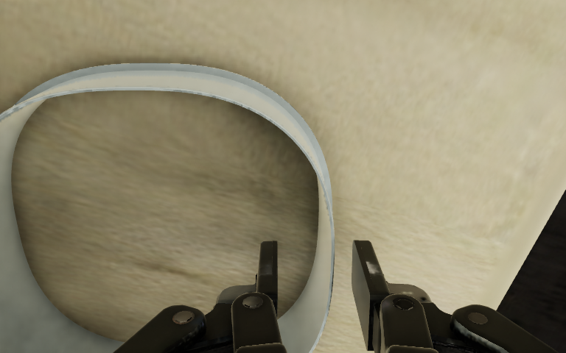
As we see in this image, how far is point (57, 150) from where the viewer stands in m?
0.175

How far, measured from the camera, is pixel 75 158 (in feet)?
0.579

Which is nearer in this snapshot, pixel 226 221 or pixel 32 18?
pixel 32 18

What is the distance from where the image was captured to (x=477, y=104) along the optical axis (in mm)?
178

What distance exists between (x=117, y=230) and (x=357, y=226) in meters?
0.103

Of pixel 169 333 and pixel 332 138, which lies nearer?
pixel 169 333

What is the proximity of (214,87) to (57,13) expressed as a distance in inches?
2.68

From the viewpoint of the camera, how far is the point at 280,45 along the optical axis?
166 mm

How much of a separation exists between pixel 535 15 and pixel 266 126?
110 mm

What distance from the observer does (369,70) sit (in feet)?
0.562

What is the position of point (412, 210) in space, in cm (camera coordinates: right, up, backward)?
(5.7, -1.5, -19.4)

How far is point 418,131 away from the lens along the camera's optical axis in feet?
0.594

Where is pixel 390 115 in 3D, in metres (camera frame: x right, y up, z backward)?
(0.043, 0.024, -0.178)

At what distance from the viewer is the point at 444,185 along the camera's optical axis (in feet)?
0.624

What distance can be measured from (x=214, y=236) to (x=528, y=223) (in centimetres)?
14.0

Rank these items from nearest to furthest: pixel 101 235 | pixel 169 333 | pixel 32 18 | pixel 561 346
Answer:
pixel 169 333 < pixel 32 18 < pixel 101 235 < pixel 561 346

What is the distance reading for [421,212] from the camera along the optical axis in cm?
19.4
